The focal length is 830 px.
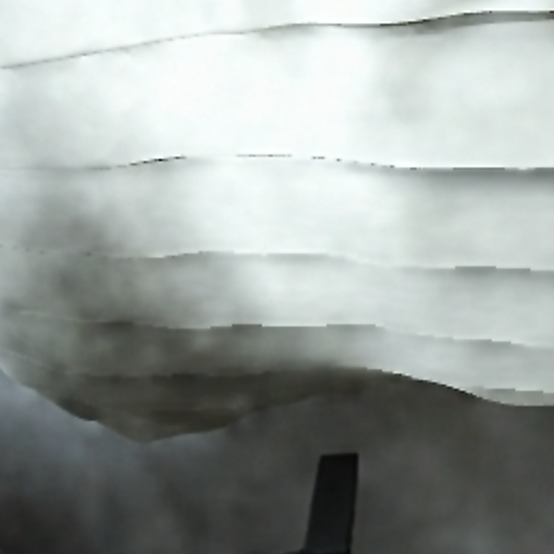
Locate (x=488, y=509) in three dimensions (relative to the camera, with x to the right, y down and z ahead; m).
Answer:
(0.058, 0.065, 0.220)

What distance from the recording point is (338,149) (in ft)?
0.273

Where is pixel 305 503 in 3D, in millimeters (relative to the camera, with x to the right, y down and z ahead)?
(8, 65, 235)

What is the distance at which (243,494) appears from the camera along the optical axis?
0.239 metres

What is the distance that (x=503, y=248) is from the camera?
0.084 meters

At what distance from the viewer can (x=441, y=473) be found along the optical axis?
0.730 feet

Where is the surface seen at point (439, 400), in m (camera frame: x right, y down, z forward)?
(0.044, 0.033, 0.219)

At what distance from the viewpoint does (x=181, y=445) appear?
0.242 meters

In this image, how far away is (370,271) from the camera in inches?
3.75

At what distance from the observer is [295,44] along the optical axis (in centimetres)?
8.2

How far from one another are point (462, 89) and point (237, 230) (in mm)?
35

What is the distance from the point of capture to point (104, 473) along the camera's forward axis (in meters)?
0.252

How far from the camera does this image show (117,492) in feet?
0.826

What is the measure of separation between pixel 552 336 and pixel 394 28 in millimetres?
39
